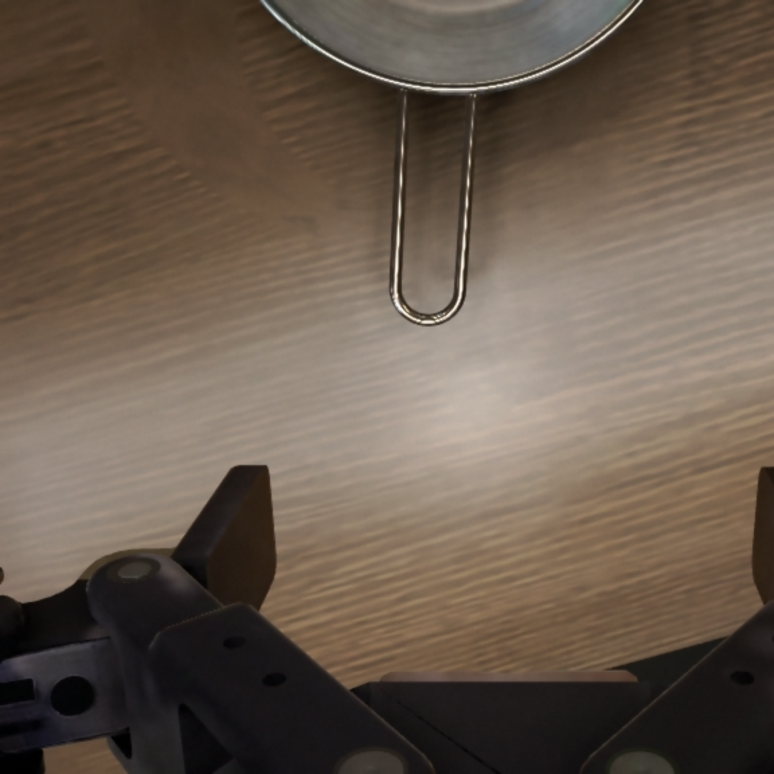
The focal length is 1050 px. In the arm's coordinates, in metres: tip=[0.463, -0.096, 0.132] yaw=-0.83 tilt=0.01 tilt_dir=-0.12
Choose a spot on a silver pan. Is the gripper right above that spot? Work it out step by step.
Silver pan: pixel (411, 42)
Where the gripper would land: (515, 301)
Error right in the picture ≈ -0.030 m
Error up in the picture ≈ 0.079 m
Picture right, in the arm's axes = (cos(yaw), sin(yaw)) = (cos(-0.83), sin(-0.83)) = (0.675, -0.738)
Picture up, in the arm's axes = (-sin(yaw), cos(yaw)) = (0.738, 0.675)
Move = error right × picture right + error up × picture up = -0.030 × (0.675, -0.738) + 0.079 × (0.738, 0.675) = (0.038, 0.075) m
Goal = tip + move = (0.463, -0.096) + (0.038, 0.075) = (0.501, -0.021) m
Distance to move = √(0.038² + 0.075²) = 0.084 m
Lined up (within 0.02 m)? 0.084 ≥ 0.02, so no
